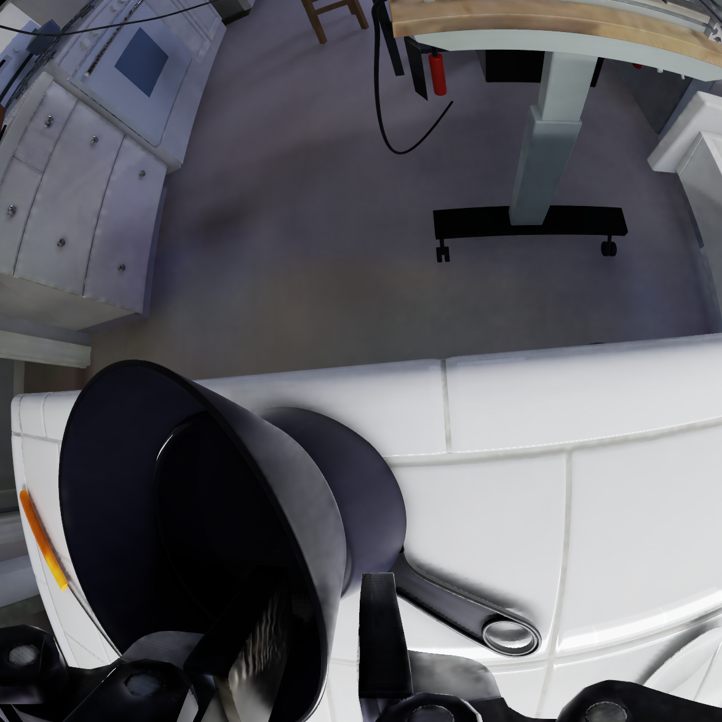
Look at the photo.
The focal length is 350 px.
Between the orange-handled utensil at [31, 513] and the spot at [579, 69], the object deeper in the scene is the spot at [579, 69].
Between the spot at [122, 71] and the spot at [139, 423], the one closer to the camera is the spot at [139, 423].
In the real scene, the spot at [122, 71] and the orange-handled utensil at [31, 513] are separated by 171.5cm, point to point.
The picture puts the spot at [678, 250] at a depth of 85.2cm.
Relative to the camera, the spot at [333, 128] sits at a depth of 126.0cm.
